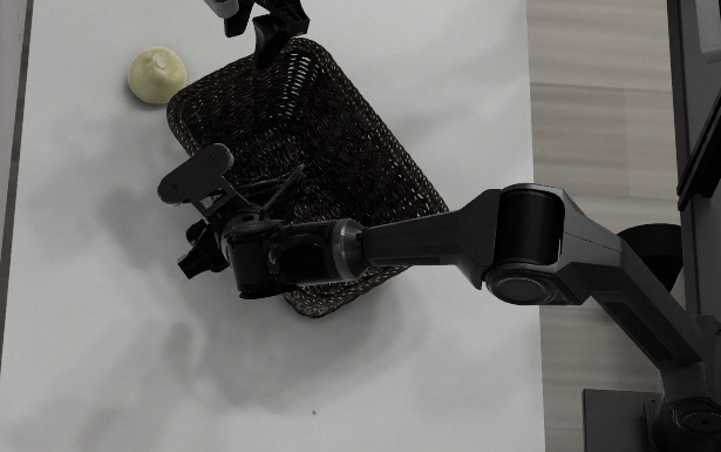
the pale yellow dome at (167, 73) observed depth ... 8.2 feet.
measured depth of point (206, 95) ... 8.0 feet.
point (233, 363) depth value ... 7.8 feet.
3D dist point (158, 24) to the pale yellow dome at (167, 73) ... 0.3 feet.
